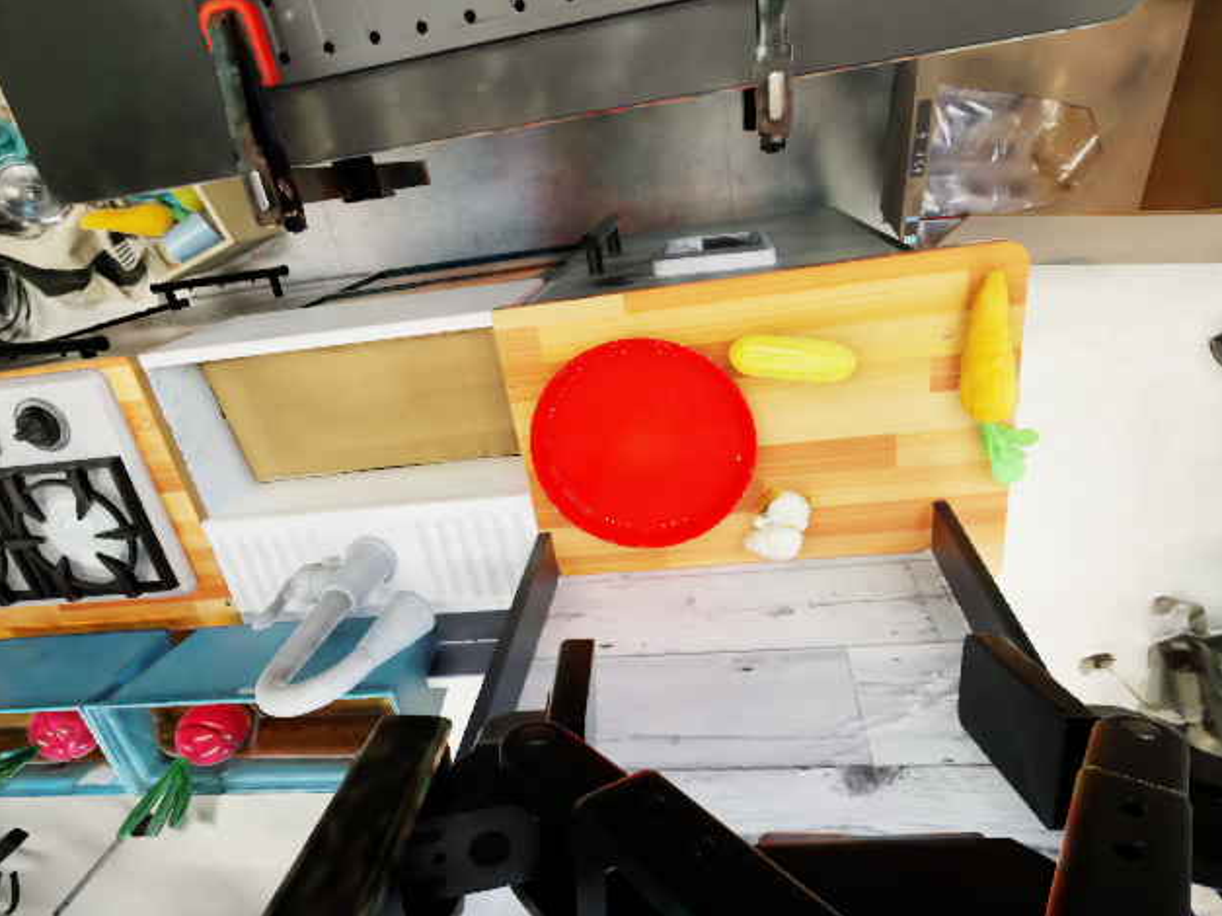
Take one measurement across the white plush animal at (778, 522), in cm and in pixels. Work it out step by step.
Actual size ≈ 6.1 cm
Edges: (767, 559), (790, 489)
Size in pixels = sqrt((790 - 767)^2 + (559 - 489)^2) = 74 px
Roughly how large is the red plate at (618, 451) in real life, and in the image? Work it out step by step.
Actual size ≈ 18.4 cm
Edges: (530, 443), (757, 443)
Size in pixels = 757 - 530 = 227 px
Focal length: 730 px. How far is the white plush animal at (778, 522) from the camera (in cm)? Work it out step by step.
Depth = focal length * actual size / size in pixels = 730 * 6.1 / 74 = 60.2 cm
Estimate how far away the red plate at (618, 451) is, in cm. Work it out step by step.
Depth = focal length * actual size / size in pixels = 730 * 18.4 / 227 = 59.2 cm
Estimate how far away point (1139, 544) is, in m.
1.214
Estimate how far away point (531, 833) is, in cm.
11.0
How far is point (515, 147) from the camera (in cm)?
103.2
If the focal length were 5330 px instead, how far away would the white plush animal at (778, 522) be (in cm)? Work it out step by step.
Depth = focal length * actual size / size in pixels = 5330 * 6.1 / 74 = 439.4 cm
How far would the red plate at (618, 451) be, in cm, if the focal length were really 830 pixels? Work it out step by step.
Depth = focal length * actual size / size in pixels = 830 * 18.4 / 227 = 67.3 cm
